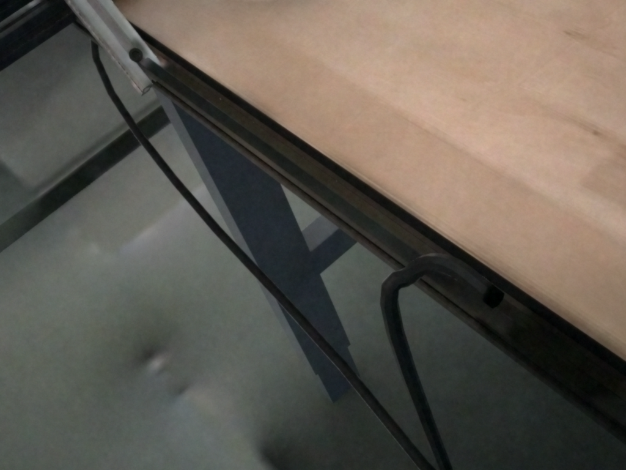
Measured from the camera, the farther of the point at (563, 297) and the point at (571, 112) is the point at (571, 112).
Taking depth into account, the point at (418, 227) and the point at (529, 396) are 3.0 ft apart.
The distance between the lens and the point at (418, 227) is 1.3 ft.
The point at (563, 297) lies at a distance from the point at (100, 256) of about 4.5 ft.
